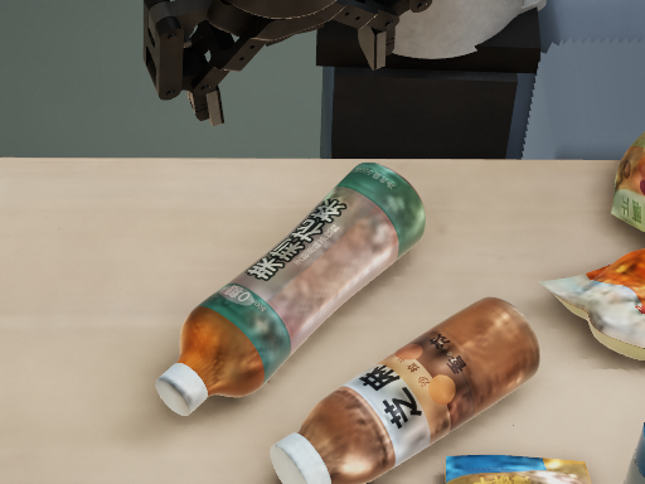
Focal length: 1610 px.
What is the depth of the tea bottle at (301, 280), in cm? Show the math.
Physical size ≈ 5.8 cm
Edges: (271, 248), (331, 313)
Apparent size = √((331 − 271)² + (313 − 248)²) = 88 px
Depth = focal length × physical size ÷ apparent size = 1610 × 5.8 ÷ 88 = 106.1 cm
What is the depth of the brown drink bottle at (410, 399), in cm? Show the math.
Physical size ≈ 16.0 cm
Edges: (320, 457), (530, 323)
Apparent size = √((530 − 320)² + (457 − 323)²) = 249 px
Depth = focal length × physical size ÷ apparent size = 1610 × 16.0 ÷ 249 = 103.5 cm
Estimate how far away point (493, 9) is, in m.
1.214
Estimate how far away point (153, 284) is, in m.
1.094
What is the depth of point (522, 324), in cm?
100.5
